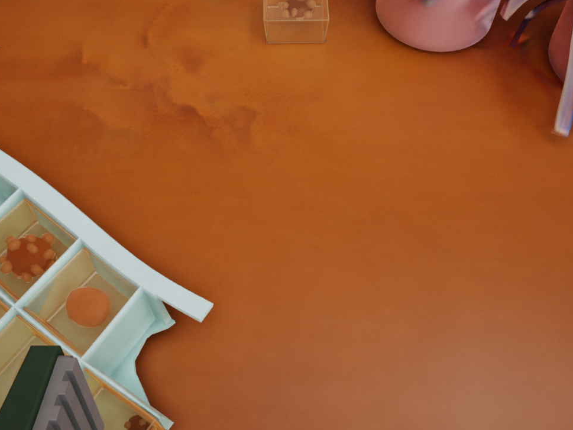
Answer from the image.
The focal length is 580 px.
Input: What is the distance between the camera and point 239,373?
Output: 20.7cm
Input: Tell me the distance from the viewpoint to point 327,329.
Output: 21.5cm
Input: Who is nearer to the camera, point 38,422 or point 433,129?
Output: point 38,422
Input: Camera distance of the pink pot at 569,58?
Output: 24.1cm
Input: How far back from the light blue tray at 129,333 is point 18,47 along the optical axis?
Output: 8.7cm
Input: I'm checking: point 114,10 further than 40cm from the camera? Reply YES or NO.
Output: NO
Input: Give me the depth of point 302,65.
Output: 28.1cm
